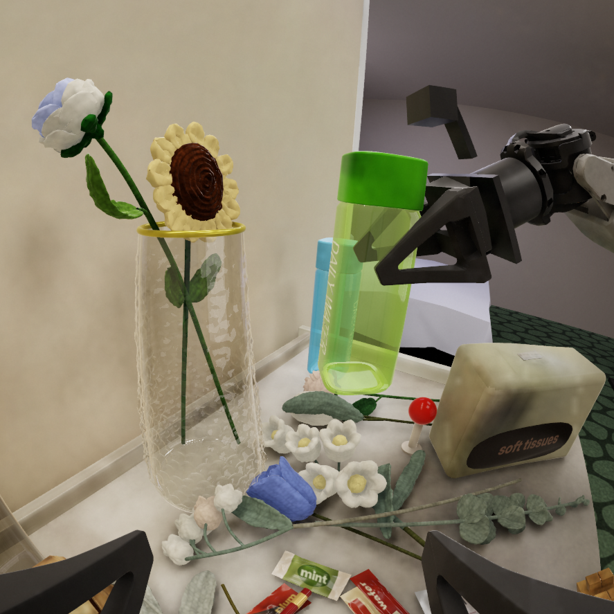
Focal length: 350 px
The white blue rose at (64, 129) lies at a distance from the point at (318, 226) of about 49.4 centimetres.
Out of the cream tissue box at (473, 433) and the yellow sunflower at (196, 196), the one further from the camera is the cream tissue box.
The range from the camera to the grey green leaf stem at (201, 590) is 18.1 centimetres.
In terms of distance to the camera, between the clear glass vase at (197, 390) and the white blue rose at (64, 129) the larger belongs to the clear glass vase.
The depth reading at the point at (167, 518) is 24.6 centimetres.
